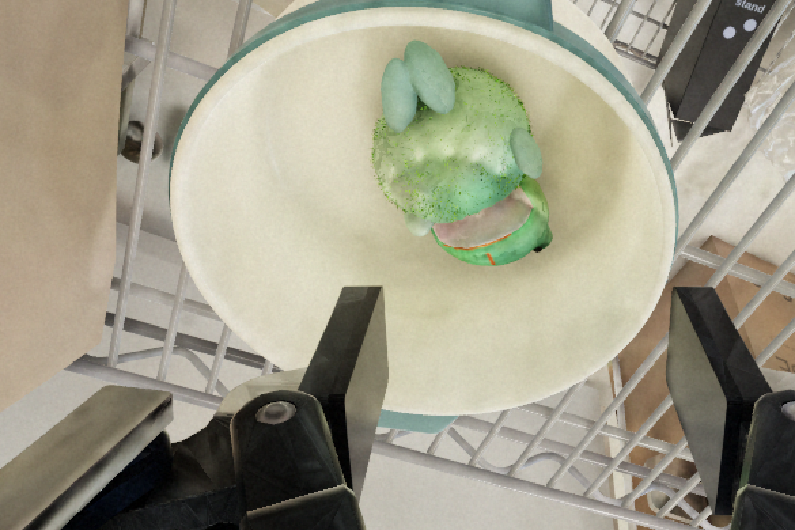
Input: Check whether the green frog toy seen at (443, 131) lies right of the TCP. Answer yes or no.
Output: No.
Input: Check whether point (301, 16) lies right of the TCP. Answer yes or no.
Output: No.
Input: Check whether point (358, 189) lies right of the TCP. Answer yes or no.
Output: No.
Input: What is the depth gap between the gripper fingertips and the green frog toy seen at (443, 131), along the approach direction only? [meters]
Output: Roughly 0.064 m ahead of the tips.
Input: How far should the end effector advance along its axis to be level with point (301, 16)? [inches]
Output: About 1.1 in along the axis.
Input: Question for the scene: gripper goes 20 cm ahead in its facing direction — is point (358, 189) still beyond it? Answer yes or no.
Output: No.
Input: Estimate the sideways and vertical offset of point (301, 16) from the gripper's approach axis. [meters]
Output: Shift 0.047 m to the left and 0.056 m up.
